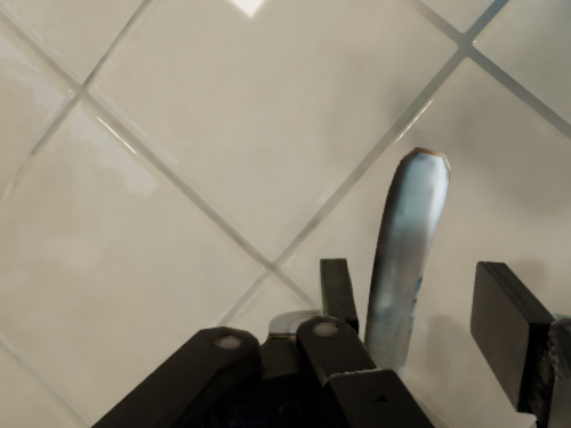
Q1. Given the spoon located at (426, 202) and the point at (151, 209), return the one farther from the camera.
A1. point at (151, 209)

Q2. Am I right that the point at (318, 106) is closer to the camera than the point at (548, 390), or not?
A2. nope

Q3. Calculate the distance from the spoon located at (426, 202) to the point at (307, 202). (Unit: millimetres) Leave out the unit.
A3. 104

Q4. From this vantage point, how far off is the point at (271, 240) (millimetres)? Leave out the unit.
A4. 253

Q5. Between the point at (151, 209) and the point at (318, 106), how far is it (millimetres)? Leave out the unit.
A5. 82

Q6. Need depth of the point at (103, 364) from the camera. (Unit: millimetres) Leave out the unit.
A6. 274

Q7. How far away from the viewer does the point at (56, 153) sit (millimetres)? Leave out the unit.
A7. 273

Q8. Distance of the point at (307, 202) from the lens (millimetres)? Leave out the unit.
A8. 248

